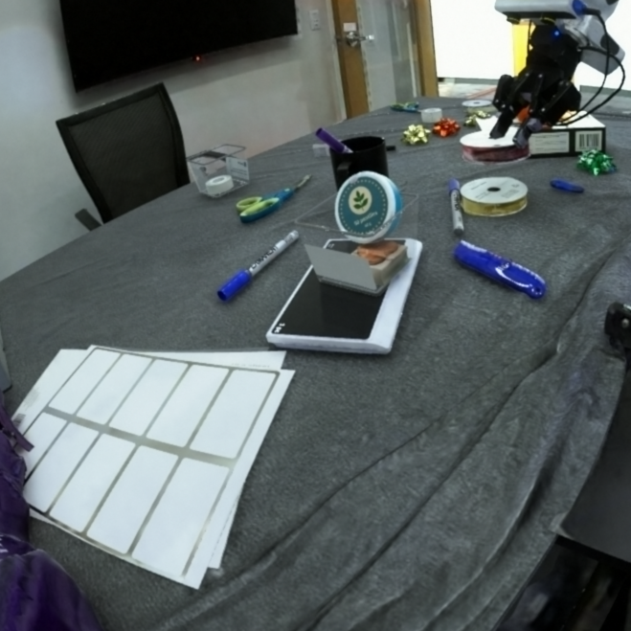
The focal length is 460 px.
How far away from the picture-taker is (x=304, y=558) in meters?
0.272

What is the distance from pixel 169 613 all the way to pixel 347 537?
0.133 metres

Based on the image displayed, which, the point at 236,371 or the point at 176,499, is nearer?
the point at 176,499

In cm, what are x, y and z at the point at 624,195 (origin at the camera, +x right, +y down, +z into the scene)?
(45.2, -16.8, 54.1)

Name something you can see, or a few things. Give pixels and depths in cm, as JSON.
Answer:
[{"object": "purple umbrella", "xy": [10, 547], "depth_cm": 26.0}, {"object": "clear container", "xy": [214, 178], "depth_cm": 82.3}, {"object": "white label sheets", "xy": [146, 430], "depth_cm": 39.0}]

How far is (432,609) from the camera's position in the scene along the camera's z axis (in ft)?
0.724

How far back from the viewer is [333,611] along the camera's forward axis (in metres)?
0.231

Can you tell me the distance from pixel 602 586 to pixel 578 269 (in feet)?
2.024

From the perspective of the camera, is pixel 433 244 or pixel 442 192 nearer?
pixel 433 244

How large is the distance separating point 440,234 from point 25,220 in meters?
1.895

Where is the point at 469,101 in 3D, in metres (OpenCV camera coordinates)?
(0.410, -0.586, 1.098)

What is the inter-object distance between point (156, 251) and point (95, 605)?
554 millimetres

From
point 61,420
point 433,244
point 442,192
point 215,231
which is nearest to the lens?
point 61,420

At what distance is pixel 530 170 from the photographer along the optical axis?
0.684 metres

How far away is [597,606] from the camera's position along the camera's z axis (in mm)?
582

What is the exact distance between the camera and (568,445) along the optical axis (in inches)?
10.66

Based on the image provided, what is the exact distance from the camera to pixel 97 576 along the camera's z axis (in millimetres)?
279

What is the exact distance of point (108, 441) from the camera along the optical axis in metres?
0.386
